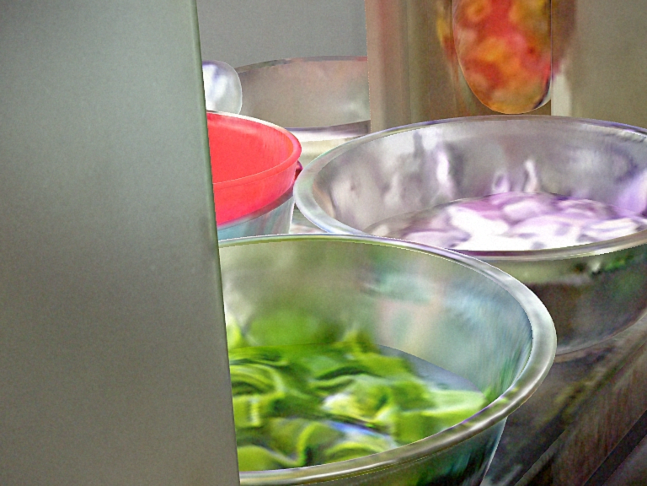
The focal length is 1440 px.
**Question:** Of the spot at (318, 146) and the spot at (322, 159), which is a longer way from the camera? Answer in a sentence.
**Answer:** Between the spot at (318, 146) and the spot at (322, 159), the object deeper in the scene is the spot at (318, 146).

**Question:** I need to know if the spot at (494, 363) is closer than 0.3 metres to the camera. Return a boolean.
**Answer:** False

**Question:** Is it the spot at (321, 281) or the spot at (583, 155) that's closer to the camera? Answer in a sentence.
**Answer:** In the depth comparison of the spot at (321, 281) and the spot at (583, 155), the closer one is the spot at (321, 281).

